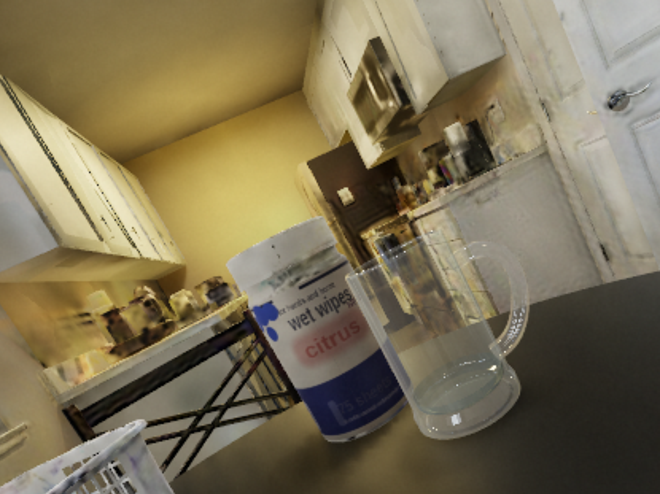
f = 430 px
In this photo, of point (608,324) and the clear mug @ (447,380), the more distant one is point (608,324).
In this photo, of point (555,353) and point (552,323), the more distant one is point (552,323).
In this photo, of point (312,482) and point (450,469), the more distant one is point (312,482).
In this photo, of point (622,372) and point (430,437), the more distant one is point (430,437).
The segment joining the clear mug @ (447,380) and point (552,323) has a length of 0.184 m.
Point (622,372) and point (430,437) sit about 0.154 m from each other.
